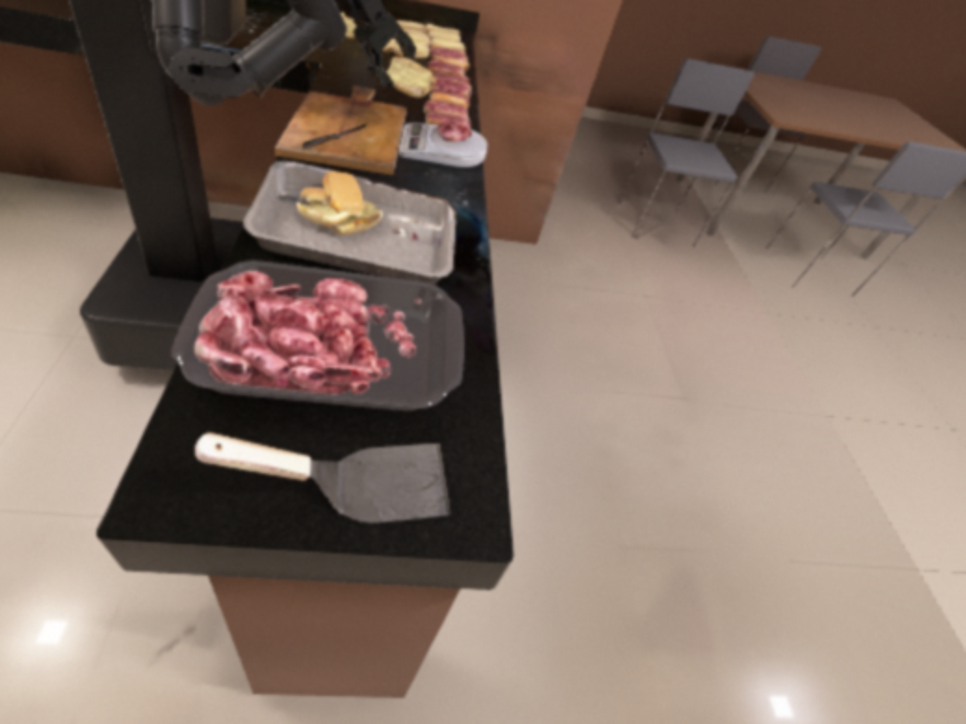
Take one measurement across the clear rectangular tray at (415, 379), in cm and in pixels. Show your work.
Actual size ≈ 43.0 cm
Opposite edges: (183, 320), (464, 351)
Size in the image = √((464 - 183)² + (351 - 320)²) = 283 px
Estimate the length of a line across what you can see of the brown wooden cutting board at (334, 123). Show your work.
Actual size ≈ 27.7 cm
Opposite edges: (293, 117), (400, 134)
Size in the image = √((400 - 293)² + (134 - 117)²) = 108 px
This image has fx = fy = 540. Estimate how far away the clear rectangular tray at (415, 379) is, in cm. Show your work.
Distance = focal length × actual size / size in the image = 540 × 43.0 / 283 = 82.0 cm
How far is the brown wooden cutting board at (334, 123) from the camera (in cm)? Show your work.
Distance = focal length × actual size / size in the image = 540 × 27.7 / 108 = 138.5 cm
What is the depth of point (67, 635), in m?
1.332
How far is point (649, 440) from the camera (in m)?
2.082
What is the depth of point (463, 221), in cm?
122.8
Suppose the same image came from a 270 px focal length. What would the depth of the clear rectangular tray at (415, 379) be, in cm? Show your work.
Distance = focal length × actual size / size in the image = 270 × 43.0 / 283 = 41.0 cm
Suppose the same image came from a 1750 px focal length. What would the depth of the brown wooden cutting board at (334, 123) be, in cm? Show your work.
Distance = focal length × actual size / size in the image = 1750 × 27.7 / 108 = 448.8 cm
